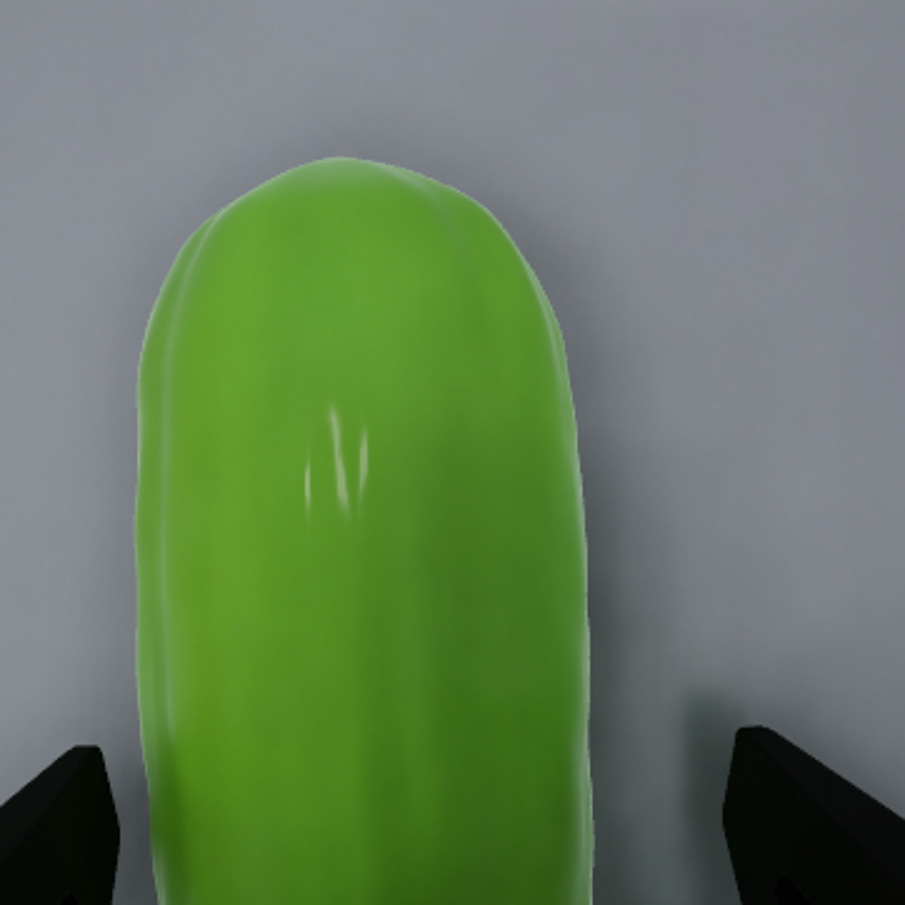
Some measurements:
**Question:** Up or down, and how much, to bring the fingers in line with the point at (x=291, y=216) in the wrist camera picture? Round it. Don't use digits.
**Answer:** Up: two inches.

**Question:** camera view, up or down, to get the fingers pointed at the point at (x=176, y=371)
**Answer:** Up.

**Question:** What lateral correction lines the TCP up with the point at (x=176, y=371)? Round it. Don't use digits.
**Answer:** Left: one inch.

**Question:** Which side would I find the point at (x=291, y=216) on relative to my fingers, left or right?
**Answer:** Left.

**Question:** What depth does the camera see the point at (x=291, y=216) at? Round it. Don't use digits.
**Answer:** Four inches.

